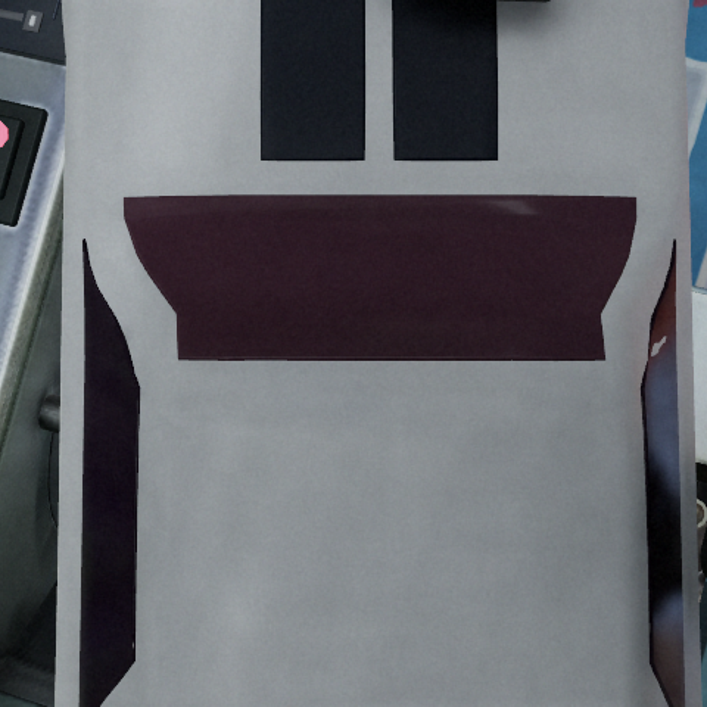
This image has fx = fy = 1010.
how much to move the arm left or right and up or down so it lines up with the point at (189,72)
left 0.5 centimeters and up 2.4 centimeters
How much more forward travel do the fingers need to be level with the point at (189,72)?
about 1.5 centimeters
